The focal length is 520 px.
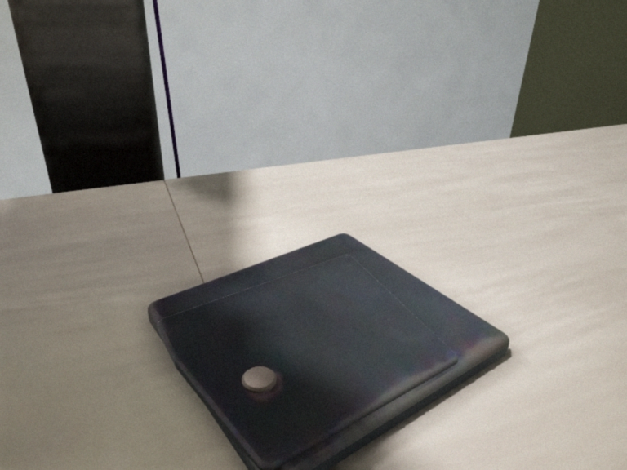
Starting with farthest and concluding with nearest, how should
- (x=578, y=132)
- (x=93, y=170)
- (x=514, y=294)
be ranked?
(x=93, y=170)
(x=578, y=132)
(x=514, y=294)

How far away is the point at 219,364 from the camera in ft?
0.656

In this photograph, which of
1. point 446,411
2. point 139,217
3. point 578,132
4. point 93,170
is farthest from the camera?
point 93,170

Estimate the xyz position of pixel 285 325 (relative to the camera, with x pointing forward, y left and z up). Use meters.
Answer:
(0.222, 0.012, -0.039)

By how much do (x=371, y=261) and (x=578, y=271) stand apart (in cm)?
11.6

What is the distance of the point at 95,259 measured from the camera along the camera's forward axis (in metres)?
0.282

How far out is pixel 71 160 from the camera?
22.09 inches

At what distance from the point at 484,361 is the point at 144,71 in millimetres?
474

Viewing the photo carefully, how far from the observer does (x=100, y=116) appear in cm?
55.2

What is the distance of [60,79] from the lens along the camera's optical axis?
52.2cm

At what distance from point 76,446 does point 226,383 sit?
54mm

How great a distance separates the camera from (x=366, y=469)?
17.2 centimetres

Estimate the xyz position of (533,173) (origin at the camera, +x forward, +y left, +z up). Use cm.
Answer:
(41.3, -17.5, 4.9)

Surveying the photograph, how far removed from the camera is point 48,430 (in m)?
0.182

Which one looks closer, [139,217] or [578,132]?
[139,217]

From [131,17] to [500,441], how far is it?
50.9 centimetres

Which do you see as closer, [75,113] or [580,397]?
[580,397]

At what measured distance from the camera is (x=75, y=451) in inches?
6.89

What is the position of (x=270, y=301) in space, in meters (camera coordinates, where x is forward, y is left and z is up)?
(0.237, 0.020, -0.030)

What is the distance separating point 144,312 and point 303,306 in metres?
0.075

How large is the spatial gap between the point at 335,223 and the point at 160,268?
111 mm

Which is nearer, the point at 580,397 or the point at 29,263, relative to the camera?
the point at 580,397

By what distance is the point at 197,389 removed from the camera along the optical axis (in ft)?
0.623
